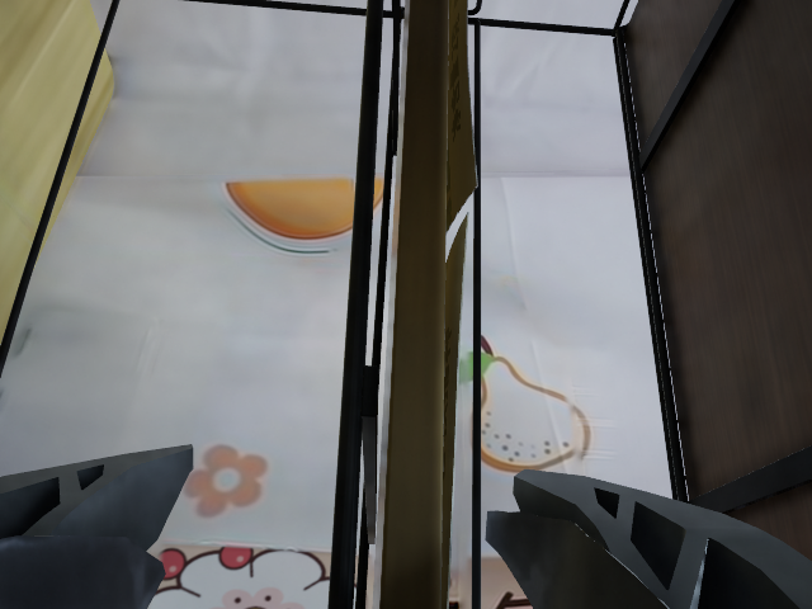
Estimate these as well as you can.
Q1. What move in the plane perpendicular to the gripper's axis makes the tool tip face the spot at 673,254 head-on (cm)? Return JSON. Positive means right and up.
A1. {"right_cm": 14.9, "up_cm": 1.2}

Q2. You're trying to reach the spot at 780,494. Move left or right? Return JSON.
A2. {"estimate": "right"}

Q3. Camera distance of the spot at 764,326 (cm)? Return JSON.
A3. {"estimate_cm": 25.1}

Q4. What's the approach distance from the fingertips to the spot at 673,254 (cm)? Return JSON.
A4. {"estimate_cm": 21.7}

Q5. Lateral offset, tool tip to the spot at 764,326 (cm)? Return JSON. Count right as positive.
A5. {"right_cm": 14.6}

